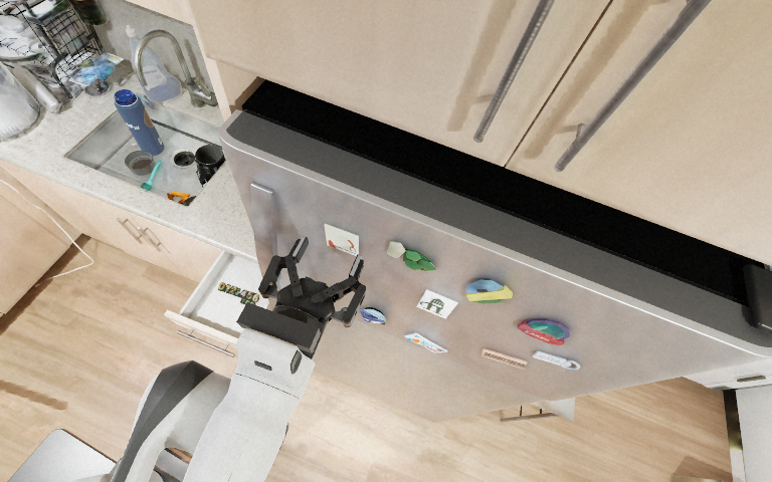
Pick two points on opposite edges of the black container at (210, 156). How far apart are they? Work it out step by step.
Actual size ≈ 13.7 cm
Opposite edges: (196, 173), (218, 146)
Apparent size = √((218 − 196)² + (173 − 146)²) = 35 px
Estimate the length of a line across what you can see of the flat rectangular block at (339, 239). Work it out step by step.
Actual size ≈ 5.5 cm
Opposite edges: (325, 234), (358, 246)
Apparent size = √((358 − 325)² + (246 − 234)²) = 35 px
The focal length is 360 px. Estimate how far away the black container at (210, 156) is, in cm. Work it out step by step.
Depth = focal length × actual size ÷ apparent size = 360 × 13.7 ÷ 35 = 140.9 cm
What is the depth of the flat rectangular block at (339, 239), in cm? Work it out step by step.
Depth = focal length × actual size ÷ apparent size = 360 × 5.5 ÷ 35 = 56.6 cm
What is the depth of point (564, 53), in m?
0.32
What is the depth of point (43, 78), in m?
1.42
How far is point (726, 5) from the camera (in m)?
0.25
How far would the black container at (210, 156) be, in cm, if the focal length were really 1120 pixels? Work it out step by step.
Depth = focal length × actual size ÷ apparent size = 1120 × 13.7 ÷ 35 = 438.4 cm
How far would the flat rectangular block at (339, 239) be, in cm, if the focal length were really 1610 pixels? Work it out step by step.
Depth = focal length × actual size ÷ apparent size = 1610 × 5.5 ÷ 35 = 253.0 cm
